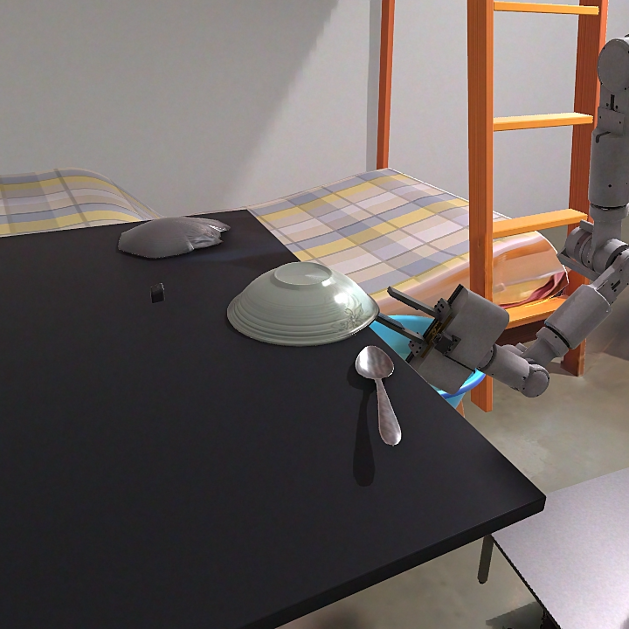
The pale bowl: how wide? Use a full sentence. The width of the pale bowl is 8.2 in.
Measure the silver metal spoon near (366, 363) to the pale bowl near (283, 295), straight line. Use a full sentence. The actual distance between the silver metal spoon near (366, 363) and the pale bowl near (283, 295) is close to 6.0 in.
